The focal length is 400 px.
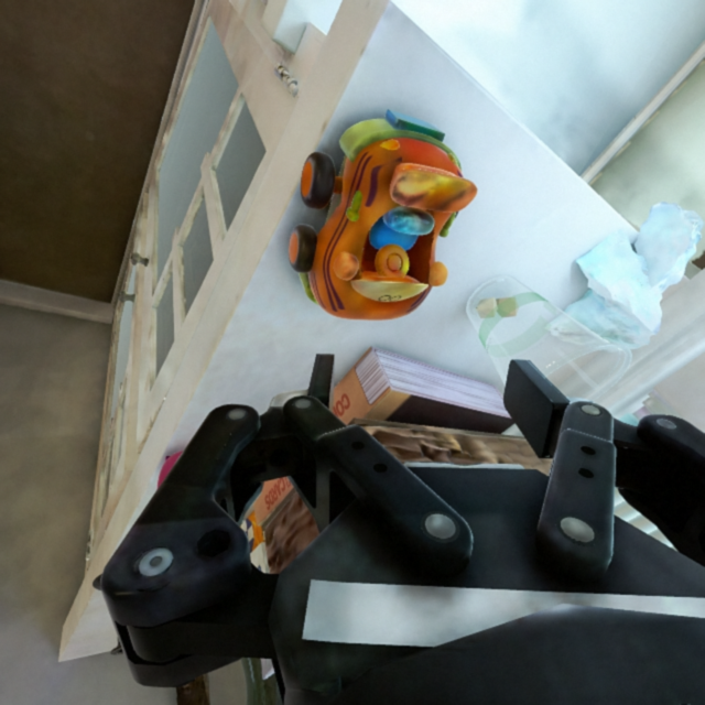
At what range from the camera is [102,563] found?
1.813 feet

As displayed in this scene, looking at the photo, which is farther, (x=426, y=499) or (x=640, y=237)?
(x=640, y=237)

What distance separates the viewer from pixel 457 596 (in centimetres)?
6.5

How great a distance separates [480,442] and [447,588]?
0.351 metres

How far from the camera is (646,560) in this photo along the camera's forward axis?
74 millimetres

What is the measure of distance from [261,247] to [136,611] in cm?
23.0

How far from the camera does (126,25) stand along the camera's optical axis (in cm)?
94.8

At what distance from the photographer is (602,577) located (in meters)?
0.070

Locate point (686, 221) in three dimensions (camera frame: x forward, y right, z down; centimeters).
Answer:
(34.1, 28.6, -11.2)

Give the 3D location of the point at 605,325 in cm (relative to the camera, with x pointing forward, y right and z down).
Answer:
(40.0, 25.4, -2.7)

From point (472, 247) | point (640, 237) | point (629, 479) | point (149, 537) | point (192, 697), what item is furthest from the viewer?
point (192, 697)

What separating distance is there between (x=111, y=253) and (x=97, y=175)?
0.260 metres

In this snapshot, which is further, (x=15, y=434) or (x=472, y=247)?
(x=15, y=434)

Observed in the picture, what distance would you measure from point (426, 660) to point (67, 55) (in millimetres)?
1364

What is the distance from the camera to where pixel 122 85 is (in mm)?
1025

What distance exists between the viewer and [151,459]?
422 mm

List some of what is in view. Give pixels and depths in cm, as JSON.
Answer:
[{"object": "crumpled tissue", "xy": [663, 247], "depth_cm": 35.1}]

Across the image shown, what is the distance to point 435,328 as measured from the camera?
0.375m
